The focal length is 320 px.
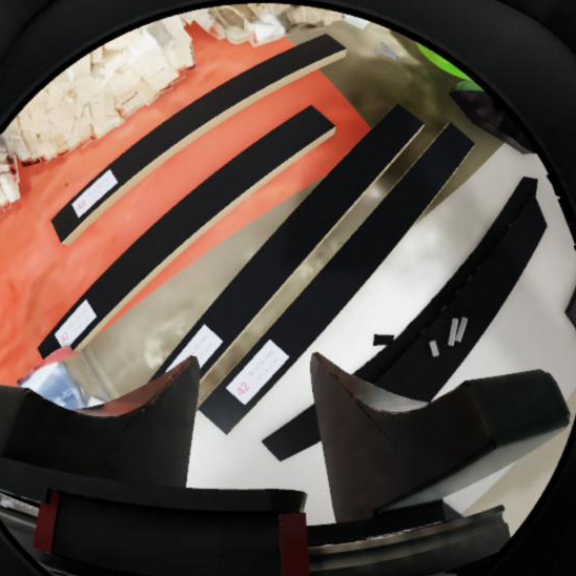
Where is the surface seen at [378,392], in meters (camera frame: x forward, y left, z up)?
(0.089, -0.027, -0.030)

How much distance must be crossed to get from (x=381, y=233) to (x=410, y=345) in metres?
0.111

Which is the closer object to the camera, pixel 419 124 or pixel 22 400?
pixel 22 400

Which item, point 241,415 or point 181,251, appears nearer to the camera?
point 241,415

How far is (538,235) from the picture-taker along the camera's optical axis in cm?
30.3

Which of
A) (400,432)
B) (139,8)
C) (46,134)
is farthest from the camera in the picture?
(46,134)

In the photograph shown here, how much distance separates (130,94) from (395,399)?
402 millimetres

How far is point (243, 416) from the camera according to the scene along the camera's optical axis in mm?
283

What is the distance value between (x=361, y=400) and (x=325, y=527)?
35mm

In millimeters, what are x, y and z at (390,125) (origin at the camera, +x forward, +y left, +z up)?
(313, -114, 180)

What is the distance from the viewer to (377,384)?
289 millimetres

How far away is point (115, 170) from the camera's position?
12.34 inches

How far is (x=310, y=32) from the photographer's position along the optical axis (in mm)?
350

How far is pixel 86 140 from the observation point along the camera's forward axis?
32.9 cm

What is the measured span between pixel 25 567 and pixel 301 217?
0.308 metres

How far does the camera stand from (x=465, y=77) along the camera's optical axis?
12.51 inches

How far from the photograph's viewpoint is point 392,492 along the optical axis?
57 millimetres
